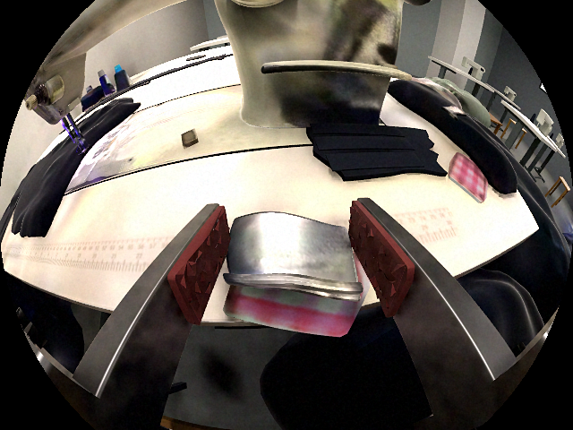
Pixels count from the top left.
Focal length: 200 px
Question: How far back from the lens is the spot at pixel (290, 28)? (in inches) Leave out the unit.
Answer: 3.7

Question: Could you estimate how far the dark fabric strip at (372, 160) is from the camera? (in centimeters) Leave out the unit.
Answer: 12.6

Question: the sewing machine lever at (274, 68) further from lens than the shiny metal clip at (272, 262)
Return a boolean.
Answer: True

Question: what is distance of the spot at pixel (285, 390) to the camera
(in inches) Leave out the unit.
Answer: 3.7

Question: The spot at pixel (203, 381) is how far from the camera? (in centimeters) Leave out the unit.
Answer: 56.8

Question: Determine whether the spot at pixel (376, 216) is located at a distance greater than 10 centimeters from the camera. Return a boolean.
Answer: False

